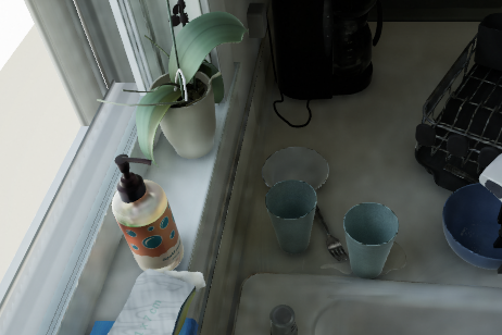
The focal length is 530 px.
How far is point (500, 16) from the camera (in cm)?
117.3
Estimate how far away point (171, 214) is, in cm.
62.0
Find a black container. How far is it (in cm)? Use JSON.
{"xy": [499, 40], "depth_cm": 114.3}
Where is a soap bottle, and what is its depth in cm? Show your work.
Location: (142, 224)
Edge pixels: (126, 238), (173, 218)
Size in the image = sqrt((173 - 126)^2 + (238 - 218)^2) = 51 px
Actual size: about 5.9 cm
Distance = focal length * actual size / size in the image = 530 * 5.9 / 51 = 61.3 cm
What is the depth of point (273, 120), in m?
1.23
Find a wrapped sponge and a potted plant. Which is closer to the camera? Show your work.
Wrapped sponge: at (137, 333), depth: about 59.2 cm
Potted plant: at (192, 83), depth: about 73.8 cm
Compare the depths: 59.2 < 73.8
Answer: wrapped sponge
